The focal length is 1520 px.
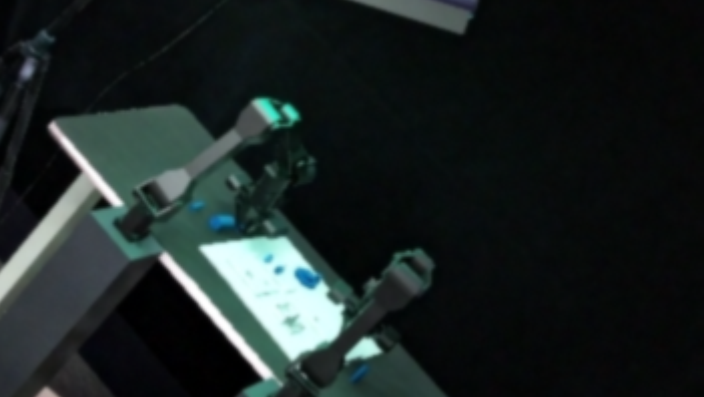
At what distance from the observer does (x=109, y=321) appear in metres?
4.372

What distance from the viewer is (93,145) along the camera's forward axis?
11.141ft

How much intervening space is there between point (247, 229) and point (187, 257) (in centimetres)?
26.4

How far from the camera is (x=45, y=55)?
3.382 meters

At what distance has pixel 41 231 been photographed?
3.707 metres

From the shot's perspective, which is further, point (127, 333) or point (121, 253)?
point (127, 333)

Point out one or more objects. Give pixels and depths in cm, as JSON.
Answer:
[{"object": "light stand", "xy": [458, 7], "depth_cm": 313.8}]

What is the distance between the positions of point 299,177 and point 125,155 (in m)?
0.404

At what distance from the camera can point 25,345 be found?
3.272 m

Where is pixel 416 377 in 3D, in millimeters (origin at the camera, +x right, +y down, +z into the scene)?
(153, 431, 3663)

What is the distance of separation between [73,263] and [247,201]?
50.4cm

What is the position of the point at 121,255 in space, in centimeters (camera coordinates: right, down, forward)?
(-48.1, 11.9, 315.0)

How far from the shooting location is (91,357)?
4.199m

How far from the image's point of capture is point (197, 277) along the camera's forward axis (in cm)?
328.0

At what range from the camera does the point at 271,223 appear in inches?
137.33

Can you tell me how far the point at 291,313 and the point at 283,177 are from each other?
1.015 feet
